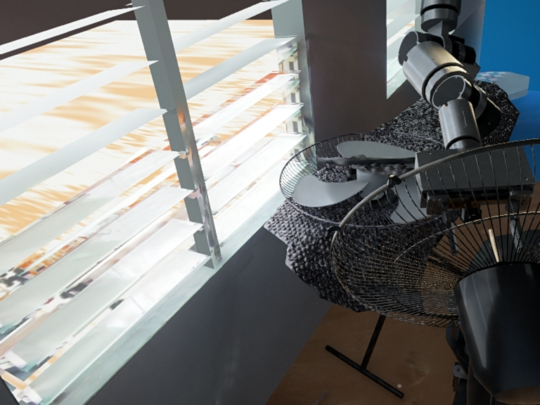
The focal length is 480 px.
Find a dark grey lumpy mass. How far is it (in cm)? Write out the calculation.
Location: (374, 168)
Opposite edges: (320, 162), (410, 167)
Span in pixels = sqrt((410 - 320)**2 + (167 - 162)**2) = 90 px
Actual span ~ 20.9 cm
Distance from the camera = focal length * actual span / span in pixels = 480 * 20.9 / 90 = 111.5 cm
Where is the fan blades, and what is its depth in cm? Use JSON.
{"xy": [366, 181], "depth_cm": 106.0}
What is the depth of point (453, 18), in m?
0.99
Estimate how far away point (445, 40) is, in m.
0.98
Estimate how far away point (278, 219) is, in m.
1.11
